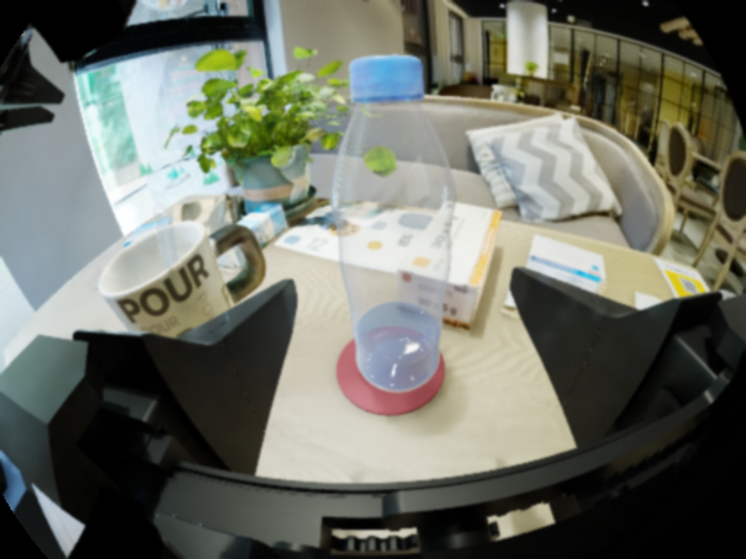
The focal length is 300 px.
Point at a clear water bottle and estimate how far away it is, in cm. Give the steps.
Pixel: (392, 291)
Endpoints: (338, 246), (451, 246)
Size in pixels = 451 - 338 = 113 px
True size ≈ 5.9 cm
Distance = focal length × true size / size in pixels = 300 × 5.9 / 113 = 15.7 cm
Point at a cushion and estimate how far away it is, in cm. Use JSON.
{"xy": [490, 172], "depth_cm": 104.6}
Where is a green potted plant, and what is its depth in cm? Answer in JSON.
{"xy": [280, 159], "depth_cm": 39.4}
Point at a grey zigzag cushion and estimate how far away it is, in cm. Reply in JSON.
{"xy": [547, 173], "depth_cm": 84.4}
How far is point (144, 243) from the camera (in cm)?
19.1
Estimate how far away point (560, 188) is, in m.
0.828
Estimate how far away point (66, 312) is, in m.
0.318
